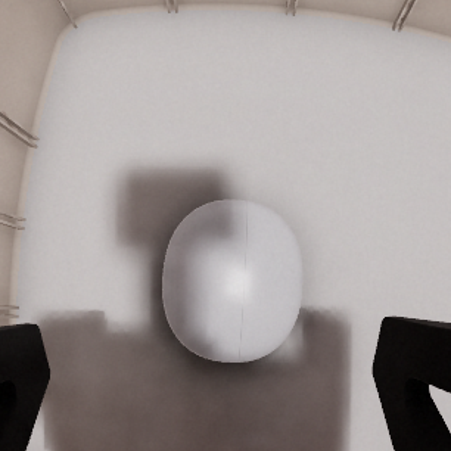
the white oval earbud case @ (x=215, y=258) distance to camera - 11.0 cm
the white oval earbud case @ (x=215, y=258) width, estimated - 4.7 cm
